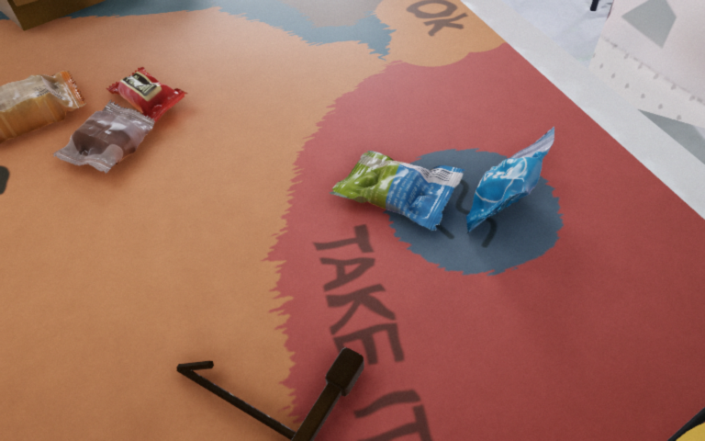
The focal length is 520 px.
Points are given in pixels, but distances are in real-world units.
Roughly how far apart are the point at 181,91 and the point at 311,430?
24.4 cm

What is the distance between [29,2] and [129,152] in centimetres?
21.2

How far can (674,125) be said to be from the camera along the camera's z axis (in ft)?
2.810

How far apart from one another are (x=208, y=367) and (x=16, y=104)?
0.761 feet

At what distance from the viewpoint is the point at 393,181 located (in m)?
0.271

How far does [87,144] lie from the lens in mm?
307

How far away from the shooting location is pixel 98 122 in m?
0.309

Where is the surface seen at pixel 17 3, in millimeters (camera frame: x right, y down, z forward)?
(-266, -172, 414)

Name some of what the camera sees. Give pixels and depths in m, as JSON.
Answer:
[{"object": "blue snack packet", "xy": [525, 175], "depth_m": 0.247}, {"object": "red candy packet", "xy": [133, 88], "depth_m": 0.340}, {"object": "yellow-orange snack pack", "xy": [43, 101], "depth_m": 0.331}, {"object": "black wire rack", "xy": [341, 381], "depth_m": 0.196}, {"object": "translucent snack pack", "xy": [106, 145], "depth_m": 0.300}]

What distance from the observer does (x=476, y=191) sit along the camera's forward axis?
26.6cm

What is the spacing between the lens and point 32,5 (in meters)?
0.431

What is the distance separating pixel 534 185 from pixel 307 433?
0.153 m

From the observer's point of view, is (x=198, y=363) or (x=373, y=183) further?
(x=373, y=183)

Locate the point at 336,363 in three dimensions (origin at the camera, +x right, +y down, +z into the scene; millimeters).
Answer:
(-6, 55, 201)

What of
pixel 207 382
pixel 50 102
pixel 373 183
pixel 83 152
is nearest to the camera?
pixel 207 382

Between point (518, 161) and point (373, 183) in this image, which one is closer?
point (518, 161)

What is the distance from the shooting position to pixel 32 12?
434 mm

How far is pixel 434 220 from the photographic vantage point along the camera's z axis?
26.1cm
